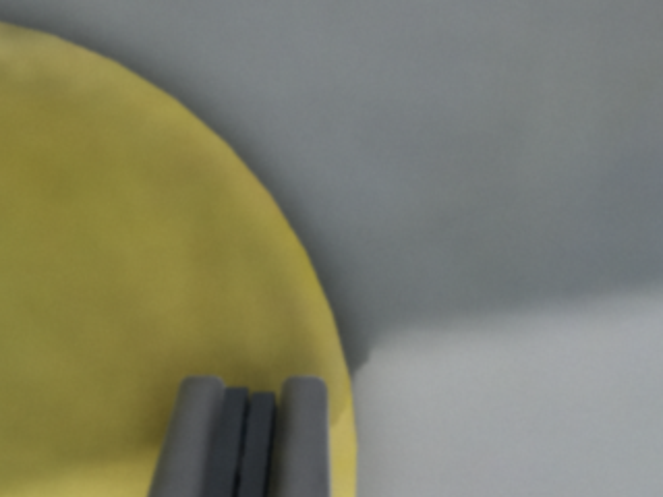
Q: Taking depth into account, what's the distance between the spot at (307, 479) and the spot at (164, 195)? Use a full sentence.
A: The distance separating the spot at (307, 479) and the spot at (164, 195) is roughly 45 mm.
Q: Distance of the spot at (307, 479) from the lens? Use a full sentence.
A: The depth of the spot at (307, 479) is 104 mm.
Q: please estimate depth for the spot at (44, 67)
Use a full sentence.
A: The camera sees the spot at (44, 67) at a depth of 137 mm.
Q: closest to cam between the spot at (247, 483) and the spot at (233, 266)? Use a full sentence.
A: The nearer to the camera, of the spot at (247, 483) and the spot at (233, 266), is the spot at (247, 483).
